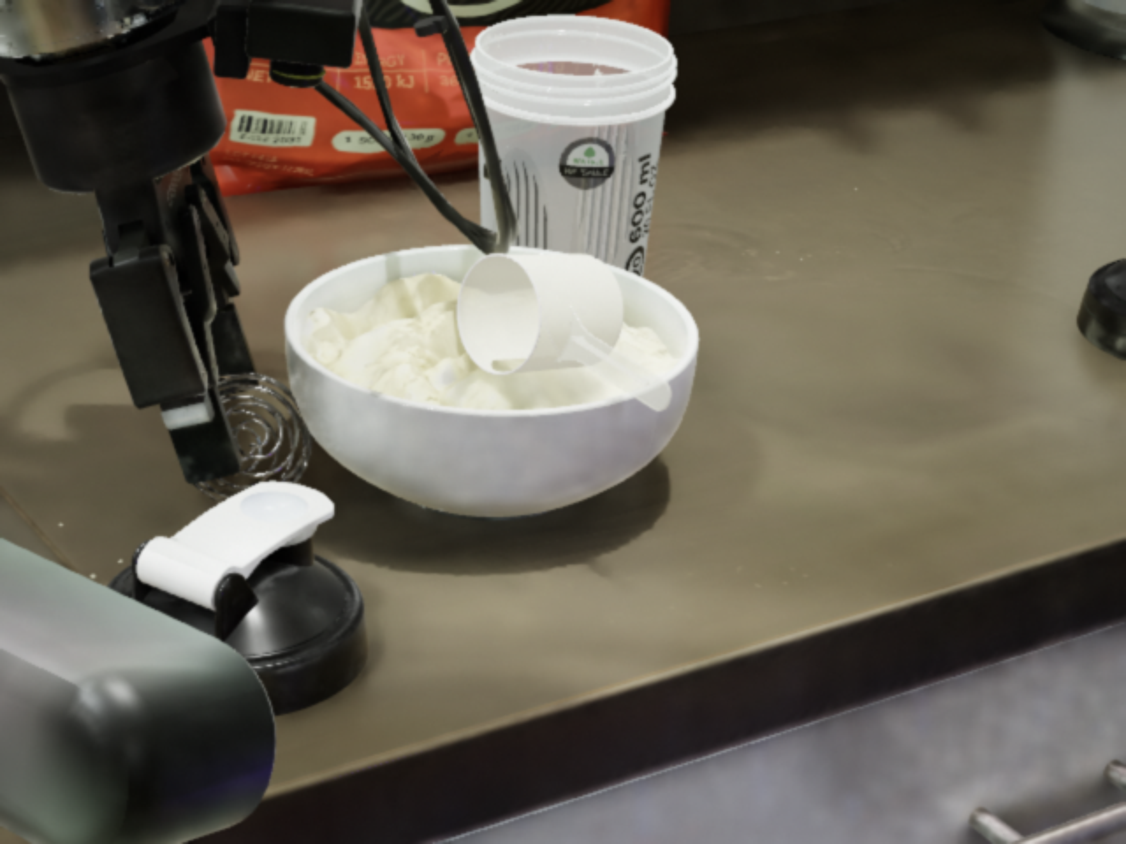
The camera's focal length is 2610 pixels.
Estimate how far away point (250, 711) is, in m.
0.393
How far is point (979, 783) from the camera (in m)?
1.078
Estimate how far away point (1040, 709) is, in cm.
108.1
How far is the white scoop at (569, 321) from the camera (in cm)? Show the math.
Real span ≈ 4.6 cm
Opposite edges: (559, 369), (585, 255)
Apparent span = sqrt((585 - 559)^2 + (369 - 255)^2) = 117 px
Distance from the camera = focal length * real span / apparent span = 2610 * 4.6 / 117 = 102.6 cm
